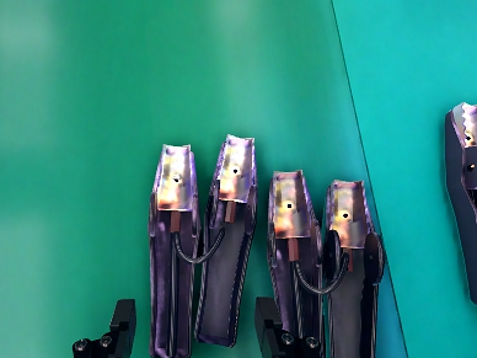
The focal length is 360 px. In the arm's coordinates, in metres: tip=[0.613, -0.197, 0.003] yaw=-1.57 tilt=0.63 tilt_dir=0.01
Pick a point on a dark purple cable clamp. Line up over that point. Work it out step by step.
Dark purple cable clamp: pixel (225, 226)
Spot straight below the gripper: (195, 305)
Error right in the image ≈ 0.018 m
Error up in the image ≈ 0.045 m
Image right, in the arm's axes = (cos(yaw), sin(yaw)) = (cos(-1.57), sin(-1.57)) = (0.001, -1.000)
Image up, in the arm's axes = (-sin(yaw), cos(yaw)) = (1.000, 0.001)
Move = error right × image right + error up × image up = 0.018 × (0.001, -1.000) + 0.045 × (1.000, 0.001) = (0.045, -0.018) m
Target = tip + move = (0.613, -0.197) + (0.045, -0.018) = (0.658, -0.215) m
Length of the move = √(0.045² + (-0.018)²) = 0.048 m
Lined up before the move (within 0.02 m)? 0.048 ≥ 0.02, so no
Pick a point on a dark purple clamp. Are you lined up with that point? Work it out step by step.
Dark purple clamp: pixel (349, 246)
Spot straight below the gripper: (195, 305)
Error right in the image ≈ 0.088 m
Error up in the image ≈ 0.032 m
Image right, in the arm's axes = (cos(yaw), sin(yaw)) = (cos(-1.57), sin(-1.57)) = (0.001, -1.000)
Image up, in the arm's axes = (-sin(yaw), cos(yaw)) = (1.000, 0.001)
Move = error right × image right + error up × image up = 0.088 × (0.001, -1.000) + 0.032 × (1.000, 0.001) = (0.032, -0.088) m
Target = tip + move = (0.613, -0.197) + (0.032, -0.088) = (0.645, -0.285) m
Length of the move = √(0.032² + (-0.088)²) = 0.094 m
Lined up (within 0.02 m)? 0.094 ≥ 0.02, so no
